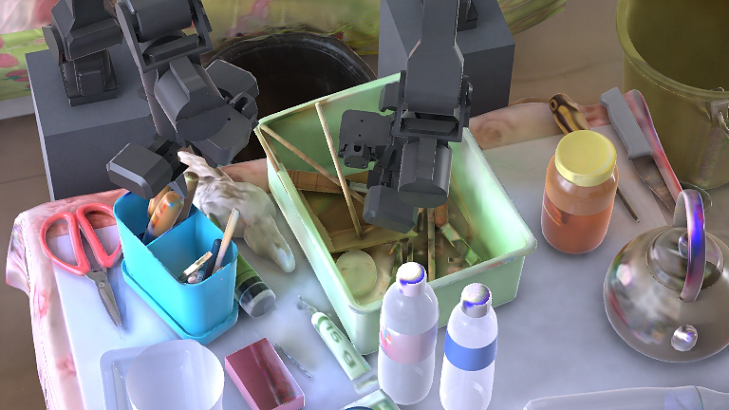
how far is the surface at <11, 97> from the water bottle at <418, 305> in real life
About 1.00 m.
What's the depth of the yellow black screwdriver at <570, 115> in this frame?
About 2.51 m.
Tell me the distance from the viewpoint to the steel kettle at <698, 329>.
About 2.28 m.
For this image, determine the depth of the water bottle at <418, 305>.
About 2.14 m.
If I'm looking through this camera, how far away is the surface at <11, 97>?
About 2.92 m.
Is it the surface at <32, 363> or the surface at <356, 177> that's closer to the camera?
The surface at <356, 177>.
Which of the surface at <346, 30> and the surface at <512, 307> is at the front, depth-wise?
The surface at <512, 307>.
